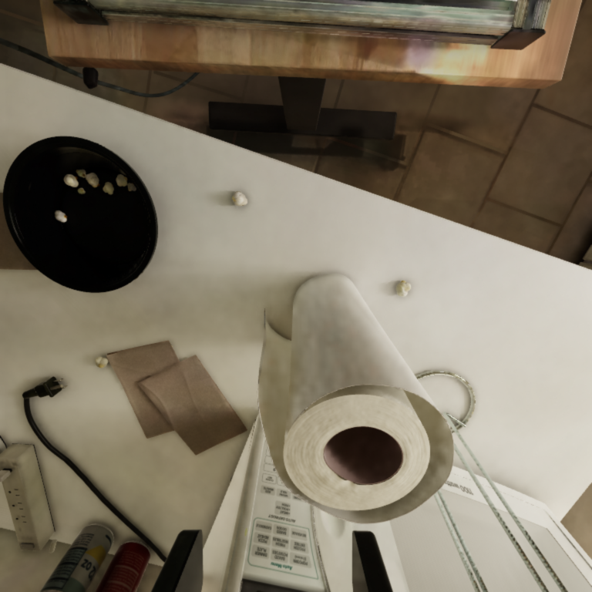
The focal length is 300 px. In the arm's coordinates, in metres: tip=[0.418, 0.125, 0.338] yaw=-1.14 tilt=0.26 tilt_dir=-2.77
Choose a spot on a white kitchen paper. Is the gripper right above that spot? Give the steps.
White kitchen paper: at (364, 412)
Spot straight below the gripper: (295, 286)
Gap right in the picture ≈ 0.044 m
Gap up in the picture ≈ 0.004 m
Picture right, in the arm's axes = (cos(yaw), sin(yaw)) = (cos(-1.14), sin(-1.14)) = (0.418, -0.909)
Picture up, in the arm's axes = (-sin(yaw), cos(yaw)) = (0.909, 0.418)
Move = gap right · picture right + gap up · picture up = 0.044 · (0.418, -0.909) + 0.004 · (0.909, 0.418) = (0.022, -0.038) m
Target = tip + move = (0.418, 0.125) + (0.022, -0.038) = (0.440, 0.087) m
Distance to move = √(0.022² + (-0.038)²) = 0.044 m
Lined up (within 0.02 m)? 0.044 ≥ 0.02, so no
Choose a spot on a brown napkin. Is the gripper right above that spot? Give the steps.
Brown napkin: at (153, 358)
Spot straight below the gripper: (295, 286)
Gap right in the picture ≈ -0.223 m
Gap up in the picture ≈ -0.117 m
Picture right, in the arm's axes = (cos(yaw), sin(yaw)) = (cos(-1.14), sin(-1.14)) = (0.418, -0.909)
Picture up, in the arm's axes = (-sin(yaw), cos(yaw)) = (0.909, 0.418)
Move = gap right · picture right + gap up · picture up = -0.223 · (0.418, -0.909) + (-0.117) · (0.909, 0.418) = (-0.200, 0.154) m
Target = tip + move = (0.418, 0.125) + (-0.200, 0.154) = (0.218, 0.279) m
Distance to move = √((-0.200)² + 0.154²) = 0.252 m
Lined up (within 0.02 m)? 0.252 ≥ 0.02, so no
